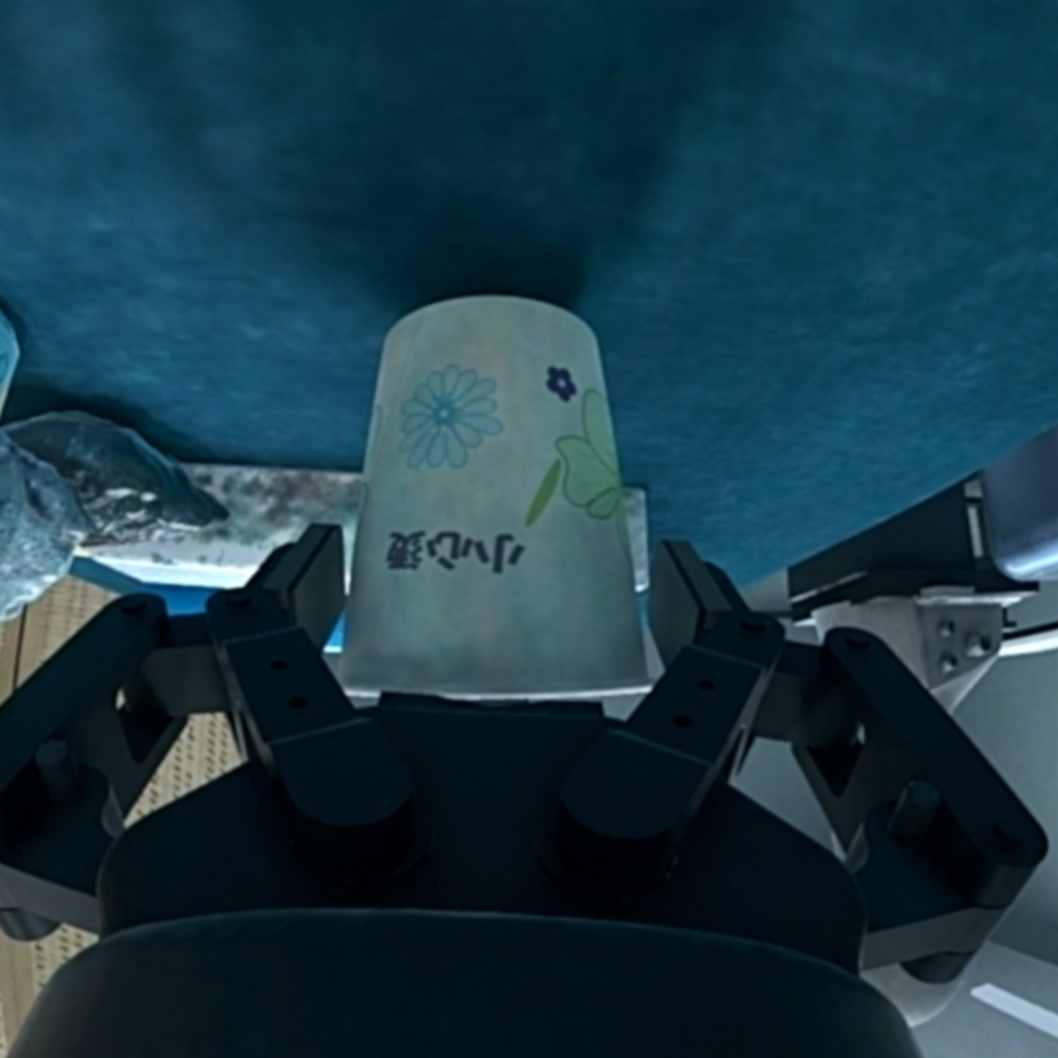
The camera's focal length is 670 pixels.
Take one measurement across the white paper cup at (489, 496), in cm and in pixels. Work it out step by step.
Actual size ≈ 5.5 cm
Opposite edges: (359, 499), (623, 494)
Size in pixels = sqrt((623 - 359)^2 + (499 - 494)^2) = 264 px
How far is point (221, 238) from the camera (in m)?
0.14
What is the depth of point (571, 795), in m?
0.06
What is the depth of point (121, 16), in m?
0.08
